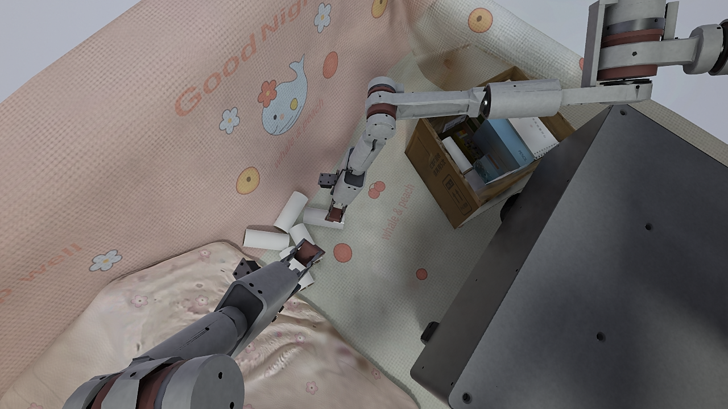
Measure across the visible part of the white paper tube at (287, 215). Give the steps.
Physical span ≈ 10.8 cm
Edges: (279, 230), (302, 193)
Span in pixels = √((302 - 279)² + (230 - 193)²) = 44 px
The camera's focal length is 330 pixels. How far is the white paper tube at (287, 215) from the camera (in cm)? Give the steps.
Depth = focal length × physical span / span in pixels = 330 × 10.8 / 44 = 81.0 cm
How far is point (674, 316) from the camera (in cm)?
44.7
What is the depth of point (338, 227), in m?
0.829
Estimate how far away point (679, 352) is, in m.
0.432
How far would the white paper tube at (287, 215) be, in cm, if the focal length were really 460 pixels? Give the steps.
Depth = focal length × physical span / span in pixels = 460 × 10.8 / 44 = 112.9 cm
